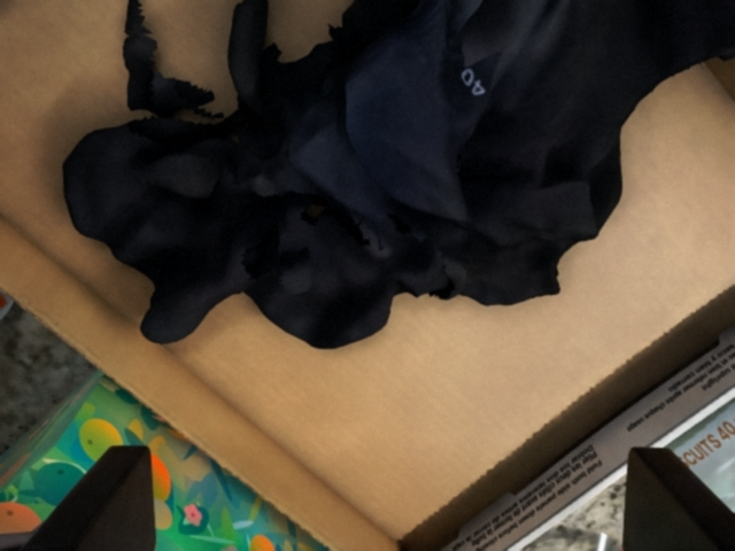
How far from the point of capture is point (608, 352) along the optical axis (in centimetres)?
40.6

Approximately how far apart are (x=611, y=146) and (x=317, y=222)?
145mm

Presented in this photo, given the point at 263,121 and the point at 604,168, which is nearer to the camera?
the point at 263,121

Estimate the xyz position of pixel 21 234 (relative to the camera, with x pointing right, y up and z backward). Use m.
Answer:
(-0.182, 0.021, -0.375)

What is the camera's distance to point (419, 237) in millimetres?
337

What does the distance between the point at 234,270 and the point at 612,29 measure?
199mm

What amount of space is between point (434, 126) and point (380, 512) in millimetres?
260

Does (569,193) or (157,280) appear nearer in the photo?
(569,193)

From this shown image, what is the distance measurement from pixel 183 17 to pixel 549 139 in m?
0.180

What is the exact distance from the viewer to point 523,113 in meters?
0.320

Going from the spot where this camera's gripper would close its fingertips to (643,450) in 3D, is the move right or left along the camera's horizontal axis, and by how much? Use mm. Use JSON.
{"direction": "right", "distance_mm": 44}

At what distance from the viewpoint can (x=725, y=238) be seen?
0.380 m

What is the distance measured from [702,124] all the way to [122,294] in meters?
0.317

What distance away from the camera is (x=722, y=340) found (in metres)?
0.396

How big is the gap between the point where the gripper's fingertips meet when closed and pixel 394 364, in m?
0.264

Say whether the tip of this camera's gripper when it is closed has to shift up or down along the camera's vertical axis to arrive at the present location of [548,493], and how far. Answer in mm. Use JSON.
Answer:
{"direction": "down", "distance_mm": 88}

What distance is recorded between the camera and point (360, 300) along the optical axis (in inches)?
14.41

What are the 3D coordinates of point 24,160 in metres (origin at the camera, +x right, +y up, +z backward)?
(-0.175, 0.059, -0.363)

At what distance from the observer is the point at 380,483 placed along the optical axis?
437 millimetres

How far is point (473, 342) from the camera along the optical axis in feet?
1.323

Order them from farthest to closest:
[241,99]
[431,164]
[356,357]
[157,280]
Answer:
[356,357] → [157,280] → [241,99] → [431,164]

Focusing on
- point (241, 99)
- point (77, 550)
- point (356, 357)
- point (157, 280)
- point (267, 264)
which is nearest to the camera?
point (77, 550)

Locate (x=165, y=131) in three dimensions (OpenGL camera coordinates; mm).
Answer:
(-95, 68, -336)

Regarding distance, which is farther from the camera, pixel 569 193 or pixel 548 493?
pixel 548 493

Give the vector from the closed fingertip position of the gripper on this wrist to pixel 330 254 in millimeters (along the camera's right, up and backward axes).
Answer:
(-22, 49, -205)

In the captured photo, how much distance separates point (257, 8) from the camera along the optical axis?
31.8 centimetres

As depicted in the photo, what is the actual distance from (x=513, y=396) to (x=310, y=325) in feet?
0.417
